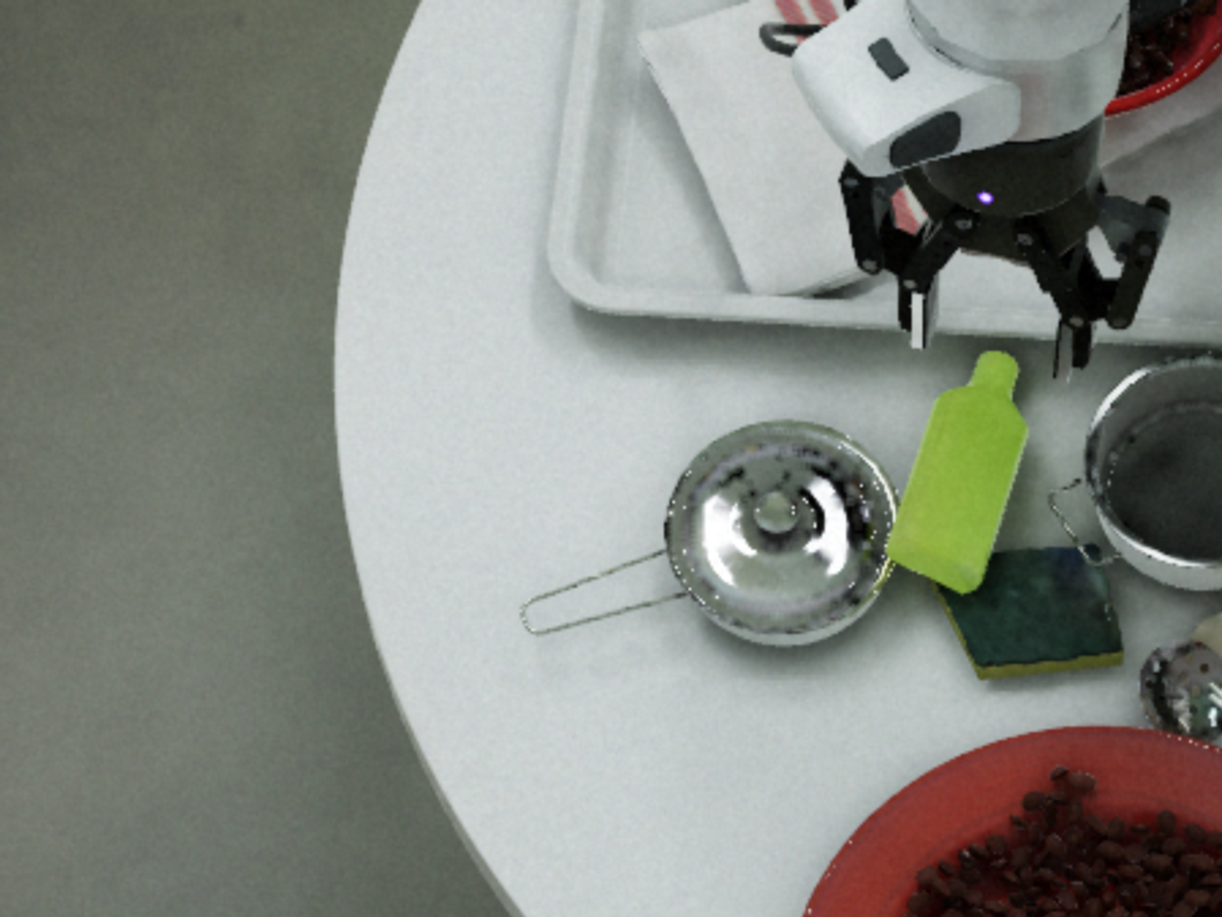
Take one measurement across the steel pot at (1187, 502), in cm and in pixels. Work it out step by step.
Actual size ≈ 10.1 cm
Edges: (1165, 581), (1215, 353)
Apparent size = √((1215 − 1165)² + (581 − 353)²) = 233 px
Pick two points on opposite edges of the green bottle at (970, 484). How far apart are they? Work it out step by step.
Actual size ≈ 4.3 cm
Edges: (913, 465), (1009, 497)
Apparent size = √((1009 − 913)² + (497 − 465)²) = 101 px
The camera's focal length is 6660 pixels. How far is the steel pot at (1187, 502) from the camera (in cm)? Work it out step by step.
Depth = focal length × actual size / apparent size = 6660 × 10.1 / 233 = 288.7 cm
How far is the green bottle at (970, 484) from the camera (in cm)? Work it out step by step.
Depth = focal length × actual size / apparent size = 6660 × 4.3 / 101 = 283.5 cm
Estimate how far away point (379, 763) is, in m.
3.60
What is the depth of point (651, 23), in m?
2.95
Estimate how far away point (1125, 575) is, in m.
2.84
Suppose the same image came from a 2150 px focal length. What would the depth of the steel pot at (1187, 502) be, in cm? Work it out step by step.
Depth = focal length × actual size / apparent size = 2150 × 10.1 / 233 = 93.2 cm
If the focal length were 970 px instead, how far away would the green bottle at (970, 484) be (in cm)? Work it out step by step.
Depth = focal length × actual size / apparent size = 970 × 4.3 / 101 = 41.3 cm
